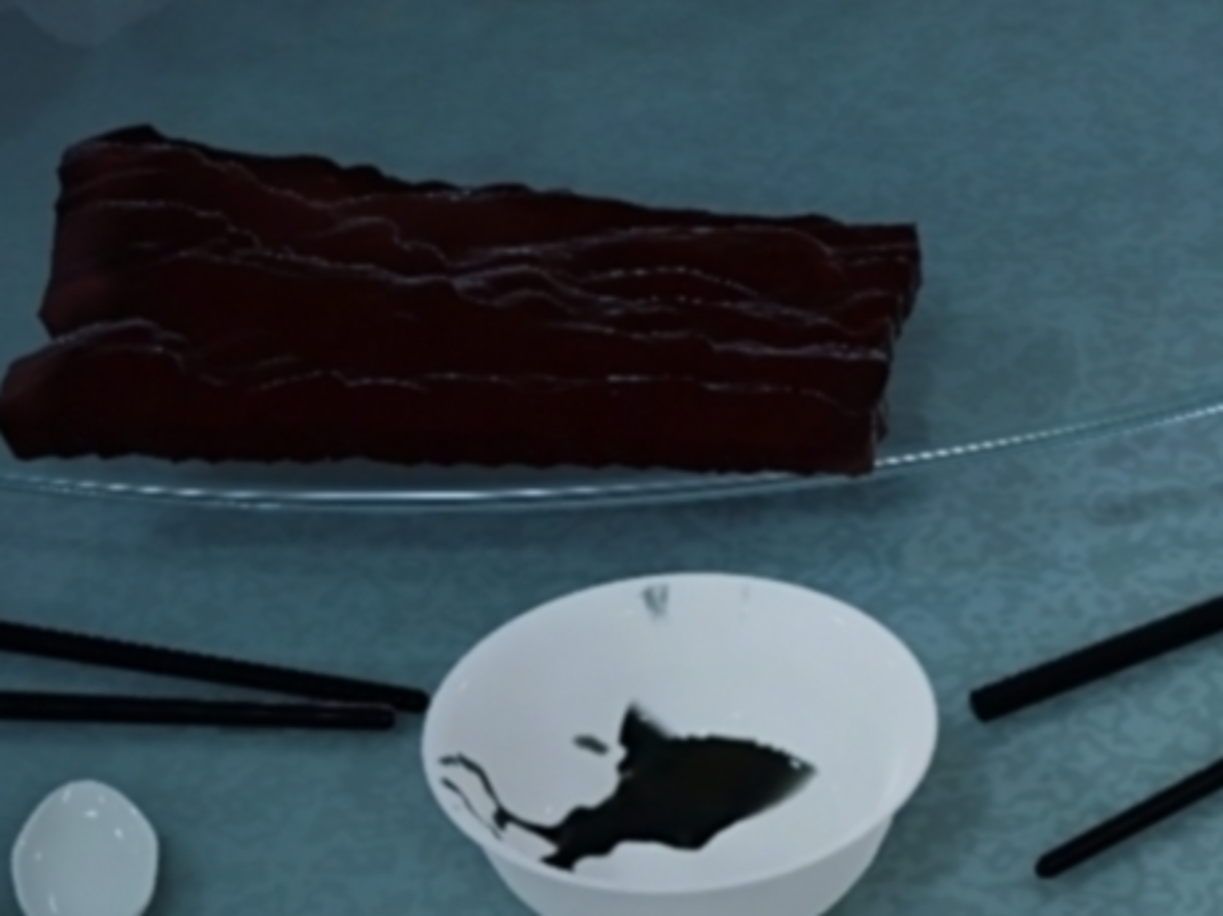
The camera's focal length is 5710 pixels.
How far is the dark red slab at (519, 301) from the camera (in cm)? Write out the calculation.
True span ≈ 21.8 cm
Edge pixels: (45, 292), (912, 310)
Span in the image = √((912 - 45)² + (310 - 292)²) = 867 px
Distance = focal length · true span / span in the image = 5710 · 21.8 / 867 = 143.6 cm
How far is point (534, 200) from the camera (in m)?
1.483
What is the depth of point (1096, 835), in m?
1.336
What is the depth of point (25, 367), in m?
1.420
